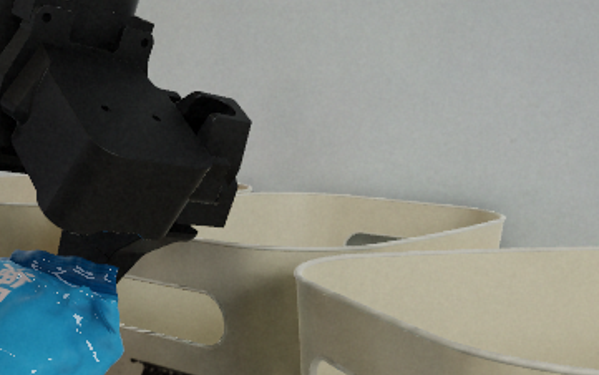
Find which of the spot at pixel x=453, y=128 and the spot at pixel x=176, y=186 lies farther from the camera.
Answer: spot at pixel x=453, y=128
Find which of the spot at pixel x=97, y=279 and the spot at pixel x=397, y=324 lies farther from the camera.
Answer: spot at pixel x=97, y=279
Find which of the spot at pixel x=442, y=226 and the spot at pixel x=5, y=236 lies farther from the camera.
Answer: spot at pixel x=442, y=226
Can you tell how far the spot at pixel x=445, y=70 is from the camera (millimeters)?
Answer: 633
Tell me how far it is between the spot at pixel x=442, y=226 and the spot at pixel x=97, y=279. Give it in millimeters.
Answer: 339
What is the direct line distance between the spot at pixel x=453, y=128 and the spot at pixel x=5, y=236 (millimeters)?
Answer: 306
